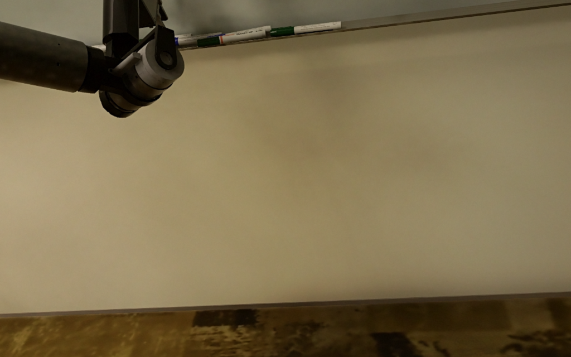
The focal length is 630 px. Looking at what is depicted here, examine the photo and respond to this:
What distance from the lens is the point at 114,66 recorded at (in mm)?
846

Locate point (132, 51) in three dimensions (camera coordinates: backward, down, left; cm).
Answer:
(-87.7, -17.6, 21.1)

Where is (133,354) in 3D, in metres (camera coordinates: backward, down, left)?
(-1.746, 0.485, 0.418)

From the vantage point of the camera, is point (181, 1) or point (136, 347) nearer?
point (181, 1)

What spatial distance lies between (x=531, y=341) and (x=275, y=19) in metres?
0.994

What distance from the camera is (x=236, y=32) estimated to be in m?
1.317

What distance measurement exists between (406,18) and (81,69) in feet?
2.347

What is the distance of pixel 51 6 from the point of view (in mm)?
1371

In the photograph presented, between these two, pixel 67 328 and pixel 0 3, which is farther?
pixel 67 328

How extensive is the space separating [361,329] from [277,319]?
238 mm

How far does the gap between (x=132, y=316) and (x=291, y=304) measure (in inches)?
18.93

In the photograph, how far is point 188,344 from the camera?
1.744 meters

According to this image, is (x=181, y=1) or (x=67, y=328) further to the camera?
(x=67, y=328)

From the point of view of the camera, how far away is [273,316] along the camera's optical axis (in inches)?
70.07

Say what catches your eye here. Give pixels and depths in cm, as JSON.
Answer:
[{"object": "marker", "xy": [317, 28], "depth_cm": 127.5}]

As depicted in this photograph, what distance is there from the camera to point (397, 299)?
1.738m

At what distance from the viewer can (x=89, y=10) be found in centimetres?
136.6

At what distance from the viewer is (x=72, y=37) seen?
1.405m
